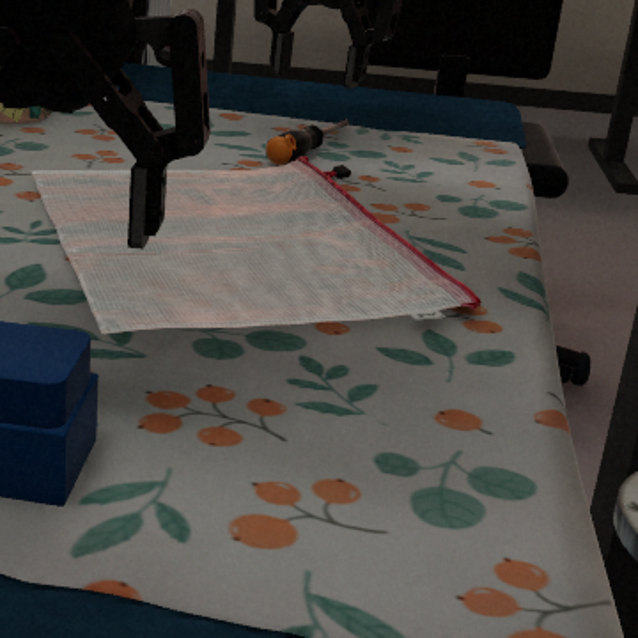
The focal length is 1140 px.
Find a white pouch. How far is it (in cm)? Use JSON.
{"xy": [241, 240], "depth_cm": 82.9}
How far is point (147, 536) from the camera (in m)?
0.48
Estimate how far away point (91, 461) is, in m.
0.54
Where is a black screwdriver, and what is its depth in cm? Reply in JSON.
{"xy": [287, 146], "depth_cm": 102.5}
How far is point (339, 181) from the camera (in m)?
1.01
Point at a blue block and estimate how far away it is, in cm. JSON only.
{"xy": [4, 420], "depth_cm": 49.2}
